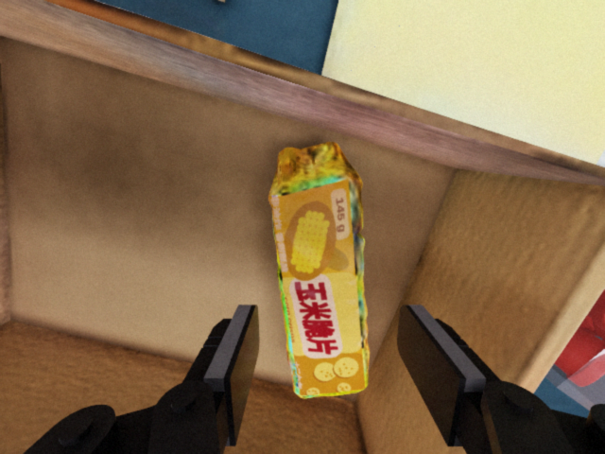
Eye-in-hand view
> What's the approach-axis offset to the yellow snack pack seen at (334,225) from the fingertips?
Something like 6.7 centimetres.
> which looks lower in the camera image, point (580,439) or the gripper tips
Point (580,439) is lower in the camera image.
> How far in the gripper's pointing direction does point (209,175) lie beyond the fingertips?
Around 11.7 centimetres forward.
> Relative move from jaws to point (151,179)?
Should be 13.0 centimetres to the left, 5.1 centimetres up and 11.8 centimetres forward.
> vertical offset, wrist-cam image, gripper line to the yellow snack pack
Looks like 2.5 centimetres up.
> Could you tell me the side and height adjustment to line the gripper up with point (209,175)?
Move 8.4 centimetres to the left and 5.4 centimetres up to align with point (209,175).
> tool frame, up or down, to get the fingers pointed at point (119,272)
To aim directly at point (119,272), the end effector must shift, in its own frame, down.
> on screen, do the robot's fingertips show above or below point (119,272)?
In the picture, the robot's fingertips are below point (119,272).
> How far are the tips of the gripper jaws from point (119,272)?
The fingertips are 21.2 centimetres from point (119,272).
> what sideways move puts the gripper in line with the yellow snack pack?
0.9 centimetres to the right to line up with the yellow snack pack.
